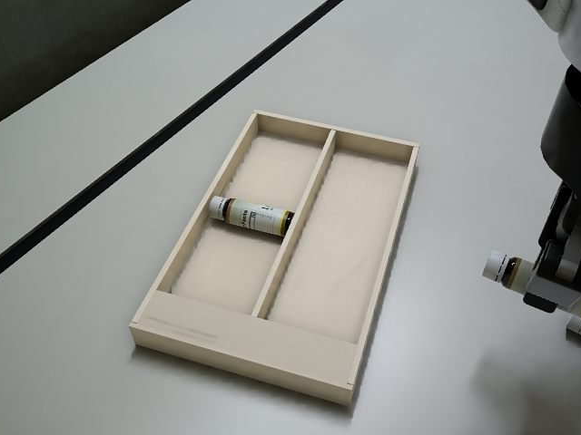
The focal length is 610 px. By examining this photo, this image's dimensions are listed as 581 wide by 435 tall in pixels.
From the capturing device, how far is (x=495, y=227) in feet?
1.882

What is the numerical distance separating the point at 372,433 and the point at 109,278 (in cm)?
25.8

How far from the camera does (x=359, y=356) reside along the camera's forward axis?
454 mm

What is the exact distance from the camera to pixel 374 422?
448mm

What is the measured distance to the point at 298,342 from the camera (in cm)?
46.3

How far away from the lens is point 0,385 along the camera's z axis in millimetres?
471

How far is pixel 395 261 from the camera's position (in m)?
0.548

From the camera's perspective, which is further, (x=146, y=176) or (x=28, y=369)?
(x=146, y=176)

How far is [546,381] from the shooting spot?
469 mm

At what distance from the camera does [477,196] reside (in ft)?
1.973

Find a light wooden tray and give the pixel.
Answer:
(351,190)

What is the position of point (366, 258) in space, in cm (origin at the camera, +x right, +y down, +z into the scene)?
(6.8, 3.7, 54.5)

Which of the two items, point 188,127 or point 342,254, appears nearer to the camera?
point 342,254

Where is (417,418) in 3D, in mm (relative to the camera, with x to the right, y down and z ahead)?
(94, 149, 450)

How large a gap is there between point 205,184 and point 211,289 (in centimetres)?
13.2

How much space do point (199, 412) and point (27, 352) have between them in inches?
5.85

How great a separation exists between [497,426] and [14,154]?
528 mm

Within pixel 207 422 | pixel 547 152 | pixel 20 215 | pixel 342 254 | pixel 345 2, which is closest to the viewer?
pixel 547 152
